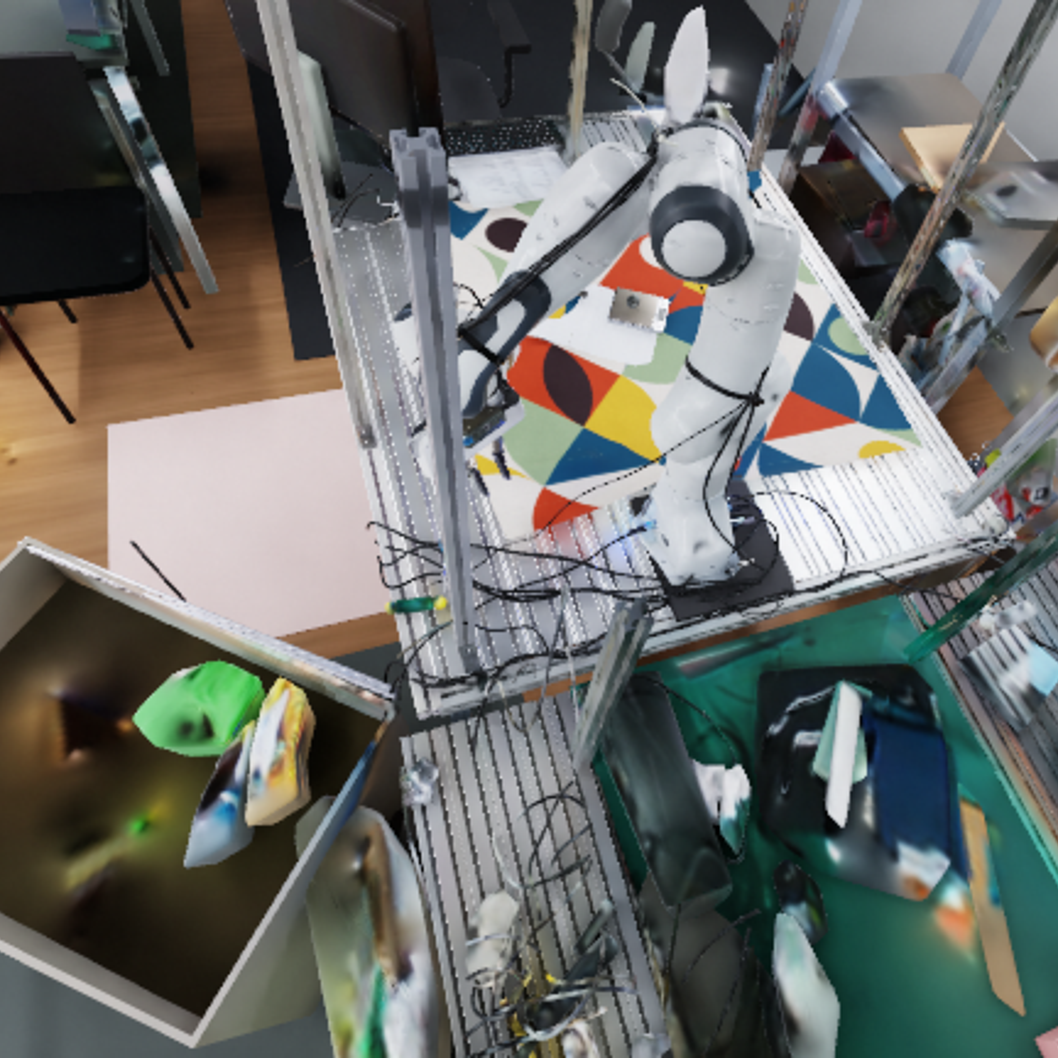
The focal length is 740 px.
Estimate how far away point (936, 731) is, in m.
1.29
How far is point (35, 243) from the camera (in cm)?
192.7
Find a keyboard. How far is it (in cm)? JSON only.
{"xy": [503, 148], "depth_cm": 186.1}
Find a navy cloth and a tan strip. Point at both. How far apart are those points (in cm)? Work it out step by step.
Navy cloth: pixel (880, 814), depth: about 120.2 cm
Tan strip: pixel (988, 931), depth: about 113.5 cm
Gap in the image plane: about 21.1 cm
Depth gap = 120.2 - 113.5 = 6.7 cm
Distance = sqrt(gap in the image plane^2 + depth gap^2) = sqrt(21.1^2 + 6.7^2) = 22.1 cm
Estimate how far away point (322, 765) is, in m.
1.27
